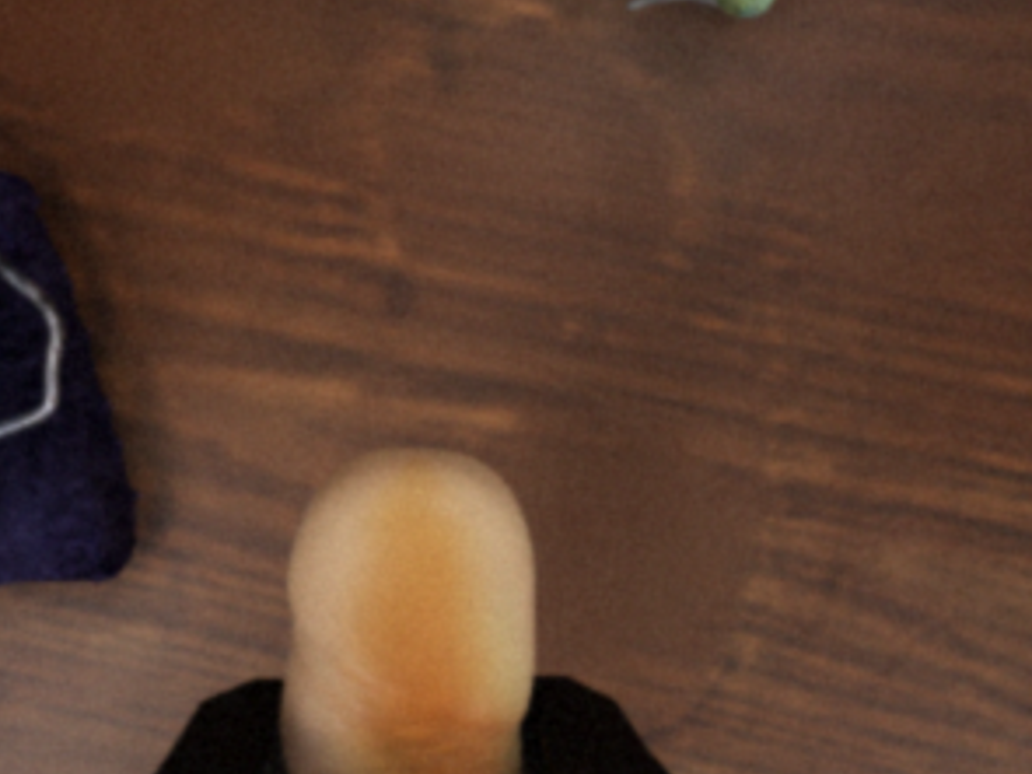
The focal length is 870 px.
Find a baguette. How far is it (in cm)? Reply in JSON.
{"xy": [425, 639], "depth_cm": 10.0}
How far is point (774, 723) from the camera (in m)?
0.233
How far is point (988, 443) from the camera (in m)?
0.217
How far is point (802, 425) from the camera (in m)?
0.218
